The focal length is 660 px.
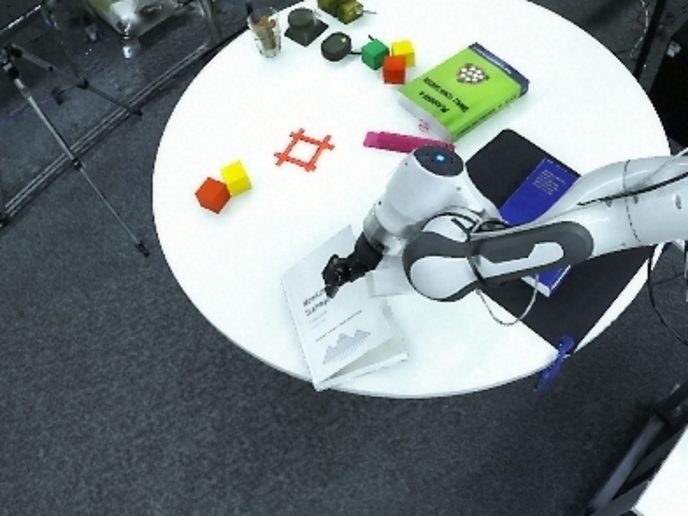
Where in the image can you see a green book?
[458,88]

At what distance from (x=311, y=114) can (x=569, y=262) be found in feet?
2.989

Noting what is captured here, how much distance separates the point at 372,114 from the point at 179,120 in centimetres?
47.1

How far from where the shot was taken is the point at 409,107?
58.75 inches

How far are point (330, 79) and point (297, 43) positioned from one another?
0.174 metres

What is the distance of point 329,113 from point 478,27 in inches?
18.67

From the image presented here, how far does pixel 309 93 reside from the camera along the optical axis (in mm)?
1570

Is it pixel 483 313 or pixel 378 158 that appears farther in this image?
pixel 378 158

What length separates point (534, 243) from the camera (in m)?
0.767

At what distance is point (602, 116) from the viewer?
1.457m

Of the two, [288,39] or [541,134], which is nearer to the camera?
[541,134]

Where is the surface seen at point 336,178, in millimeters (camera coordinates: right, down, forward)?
(-19, -173, 1433)

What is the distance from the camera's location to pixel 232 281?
52.47 inches

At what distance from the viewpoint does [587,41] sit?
62.66 inches

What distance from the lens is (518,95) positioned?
149.0 centimetres

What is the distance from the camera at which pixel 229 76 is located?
5.366 ft

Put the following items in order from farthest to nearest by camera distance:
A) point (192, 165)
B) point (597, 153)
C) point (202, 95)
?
point (202, 95) → point (192, 165) → point (597, 153)

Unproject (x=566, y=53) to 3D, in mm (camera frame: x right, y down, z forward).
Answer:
(547, -536, 1572)
